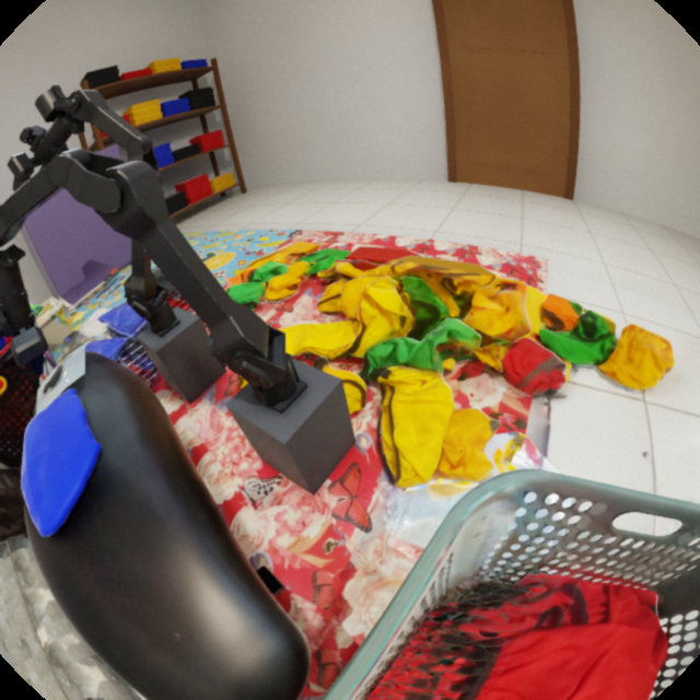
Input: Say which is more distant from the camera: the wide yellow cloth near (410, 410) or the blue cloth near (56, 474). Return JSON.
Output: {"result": "wide yellow cloth"}
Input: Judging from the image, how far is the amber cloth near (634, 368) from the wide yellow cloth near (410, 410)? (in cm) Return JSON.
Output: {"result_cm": 63.2}
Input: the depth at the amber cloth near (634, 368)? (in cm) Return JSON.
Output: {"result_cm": 60.3}
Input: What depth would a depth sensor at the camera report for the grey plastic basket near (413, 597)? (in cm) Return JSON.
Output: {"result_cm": 17.2}
